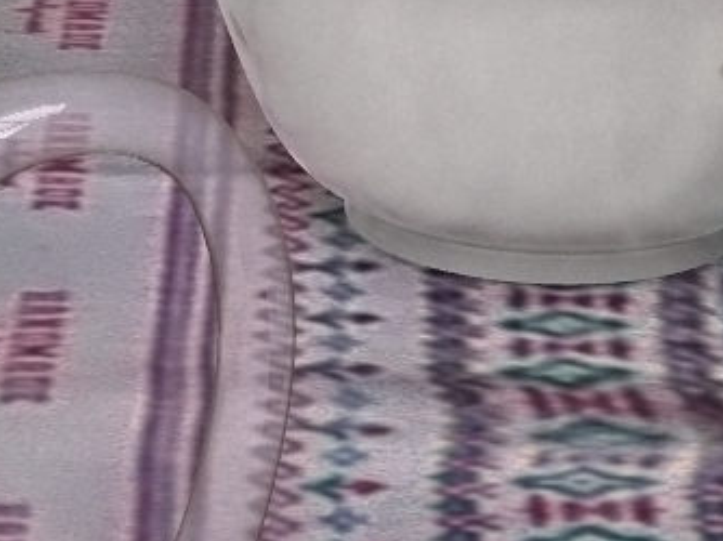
Question: Could you estimate how far the surface at (319, 85) is from the camera?
Answer: Depth: 24.5 inches.

Question: Tell me the distance from the viewpoint to the surface at (479, 124).
Answer: The surface at (479, 124) sits about 24.1 inches away.

Question: From the surface at (708, 130), how far is the surface at (479, 124)?
Answer: ~1.1 inches

Question: How far apart, point to point, are the surface at (622, 115) and the surface at (581, 154)?
Answer: approx 0.3 inches

Question: Say the depth of the surface at (581, 154).
Answer: Close to 24.2 inches.

